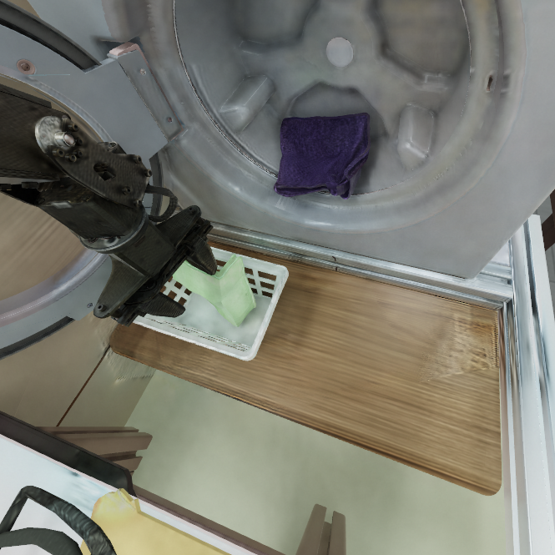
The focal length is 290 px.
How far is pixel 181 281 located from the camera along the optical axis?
33.4 cm

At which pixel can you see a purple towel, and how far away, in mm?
(340, 149), 301 mm

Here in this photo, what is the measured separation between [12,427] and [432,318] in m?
0.386

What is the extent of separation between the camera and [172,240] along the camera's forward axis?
0.237 meters

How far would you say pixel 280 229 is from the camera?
35.0cm

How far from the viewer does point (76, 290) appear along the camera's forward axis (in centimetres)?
29.0

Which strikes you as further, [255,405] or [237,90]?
[255,405]

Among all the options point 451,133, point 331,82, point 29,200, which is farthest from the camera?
point 331,82

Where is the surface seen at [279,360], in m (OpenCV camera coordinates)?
(0.012, 0.084, 0.347)

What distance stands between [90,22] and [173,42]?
5.0 cm

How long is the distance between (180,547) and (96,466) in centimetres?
8.5

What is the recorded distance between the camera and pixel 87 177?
14.9 centimetres

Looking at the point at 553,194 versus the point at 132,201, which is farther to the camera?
the point at 553,194

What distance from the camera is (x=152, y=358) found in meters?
0.383

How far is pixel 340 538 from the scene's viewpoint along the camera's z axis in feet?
1.006

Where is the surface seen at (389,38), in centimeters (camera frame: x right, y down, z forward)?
(10.2, -21.7, 21.2)

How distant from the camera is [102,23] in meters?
0.191

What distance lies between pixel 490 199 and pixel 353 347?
0.210 meters

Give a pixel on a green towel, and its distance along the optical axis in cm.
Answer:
(226, 293), 31.5 cm
